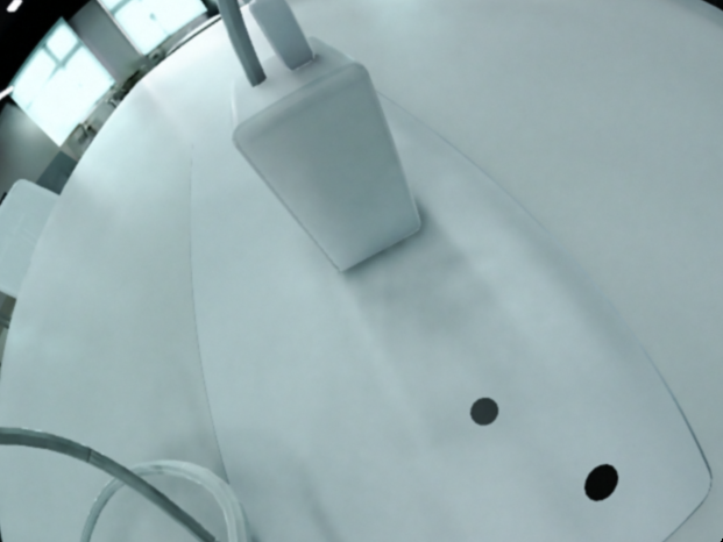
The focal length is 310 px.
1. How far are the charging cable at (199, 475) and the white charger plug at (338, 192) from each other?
69 millimeters
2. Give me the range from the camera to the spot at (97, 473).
85 millimeters
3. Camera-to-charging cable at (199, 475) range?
50 millimeters
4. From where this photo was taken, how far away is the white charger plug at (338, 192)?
67 millimeters
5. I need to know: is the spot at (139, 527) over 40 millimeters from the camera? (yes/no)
yes
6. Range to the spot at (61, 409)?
116 millimeters
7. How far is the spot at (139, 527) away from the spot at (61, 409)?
113 millimeters
